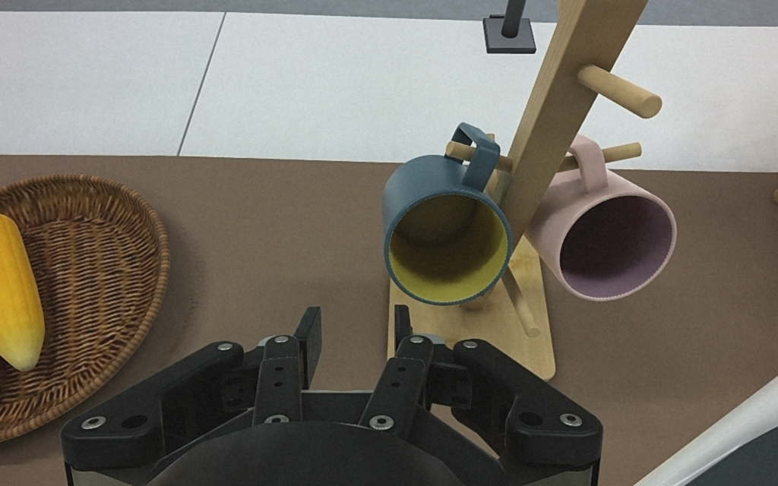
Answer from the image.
### how much to move the arm left or right and up or down so it lines up with the blue mug @ [456, 249]
(1) 6.7 cm left / 0.1 cm up
(2) 6.7 cm right / 0.1 cm up
2

### how much to move the arm left or right and up or down so it lines up with the point at [194, 190]
(1) 21.8 cm right / 2.7 cm up
(2) 21.8 cm left / 2.7 cm up
(3) 21.8 cm left / 2.7 cm down
(4) 21.8 cm right / 2.7 cm down
2

### Is the gripper pointing at the point at [392, 288] tightly enough, meaning within 5 cm?
(1) No
(2) Yes
1

### Compute the distance from the fingertips to the point at [22, 306].
(1) 18.0 cm
(2) 38.8 cm
2

### What is the depth gap between the gripper fingertips and the blue mug @ [456, 249], along the approach direction only?
(1) 15.3 cm
(2) 23.6 cm
1

### In this picture, how far from the camera is the point at [392, 288]?
(1) 224.1 cm
(2) 47.5 cm
(3) 103.2 cm
2

### how far ahead of the gripper tips is the point at [194, 190] along its axis
(1) 76.9 cm
(2) 113.8 cm
(3) 51.9 cm
(4) 35.1 cm
4

